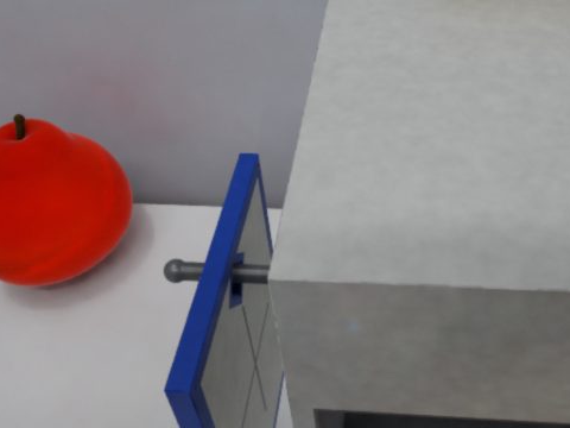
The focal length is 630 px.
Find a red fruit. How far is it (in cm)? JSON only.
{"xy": [44, 202], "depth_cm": 31.1}
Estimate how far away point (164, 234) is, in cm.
38.1
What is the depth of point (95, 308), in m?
0.341
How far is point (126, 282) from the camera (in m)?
0.354
